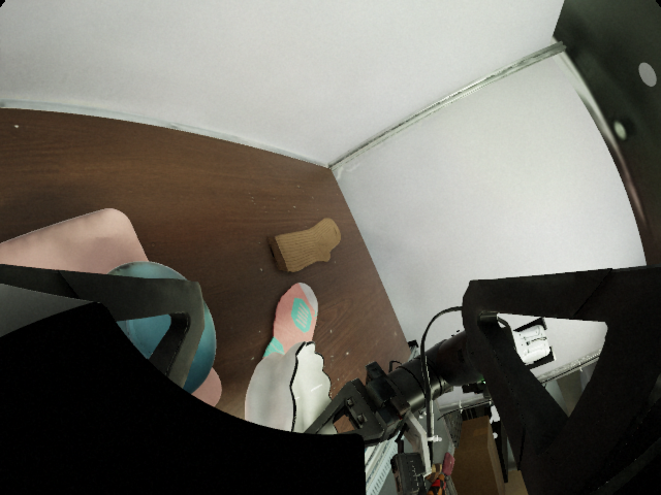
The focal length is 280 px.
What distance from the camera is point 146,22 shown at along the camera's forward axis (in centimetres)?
22.7

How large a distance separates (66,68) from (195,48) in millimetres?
203

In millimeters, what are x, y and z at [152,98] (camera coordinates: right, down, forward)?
(-304, -255, 366)

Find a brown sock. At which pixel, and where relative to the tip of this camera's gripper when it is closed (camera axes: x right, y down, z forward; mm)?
(312,239), offset (-44, -36, 566)

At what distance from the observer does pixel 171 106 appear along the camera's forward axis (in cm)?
41.2

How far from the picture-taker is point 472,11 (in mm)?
406

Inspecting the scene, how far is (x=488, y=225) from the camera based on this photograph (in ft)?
2.648

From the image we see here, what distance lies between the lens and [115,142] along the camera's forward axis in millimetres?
309

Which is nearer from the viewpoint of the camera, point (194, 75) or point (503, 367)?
point (503, 367)

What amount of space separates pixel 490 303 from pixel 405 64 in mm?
686

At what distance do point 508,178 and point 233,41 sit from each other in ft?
2.750

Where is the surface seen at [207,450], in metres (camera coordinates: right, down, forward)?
(-0.009, 0.014, 0.015)

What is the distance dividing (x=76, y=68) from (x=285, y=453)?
48.3cm

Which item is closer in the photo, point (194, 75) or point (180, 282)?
point (180, 282)

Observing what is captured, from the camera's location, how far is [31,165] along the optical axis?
0.188 metres

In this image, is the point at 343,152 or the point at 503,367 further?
the point at 343,152

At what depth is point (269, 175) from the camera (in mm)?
621

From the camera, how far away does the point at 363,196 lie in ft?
3.268
